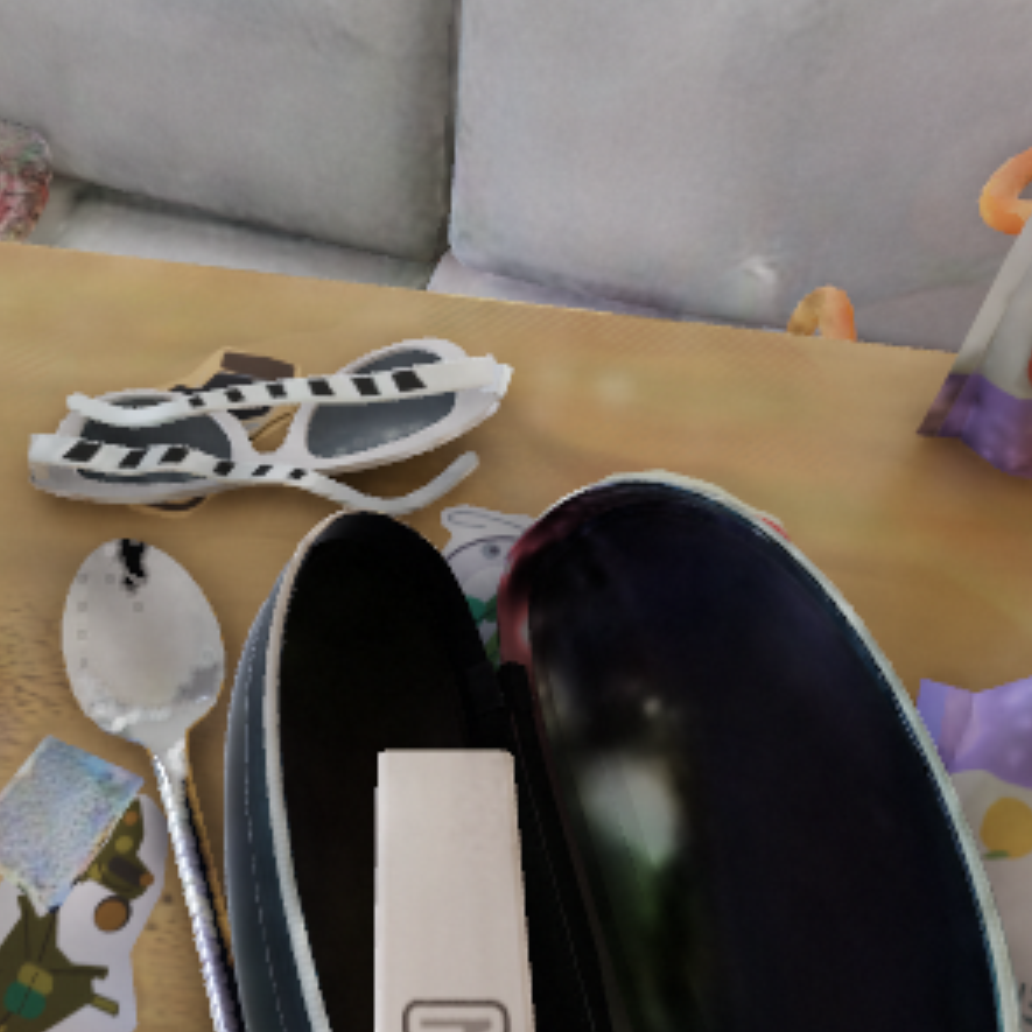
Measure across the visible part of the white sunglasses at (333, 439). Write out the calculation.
True span ≈ 12.3 cm
Edge pixels: (35, 489), (496, 412)
Span in pixels = √((496 − 35)² + (489 − 412)²) = 467 px
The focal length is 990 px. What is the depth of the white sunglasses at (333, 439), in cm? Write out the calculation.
Distance from the camera = focal length × true span / span in pixels = 990 × 12.3 / 467 = 26.1 cm
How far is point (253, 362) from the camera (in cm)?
29.7
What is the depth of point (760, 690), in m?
0.203
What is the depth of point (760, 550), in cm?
19.4
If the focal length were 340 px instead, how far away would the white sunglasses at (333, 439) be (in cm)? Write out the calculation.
Distance from the camera = focal length × true span / span in pixels = 340 × 12.3 / 467 = 9.0 cm
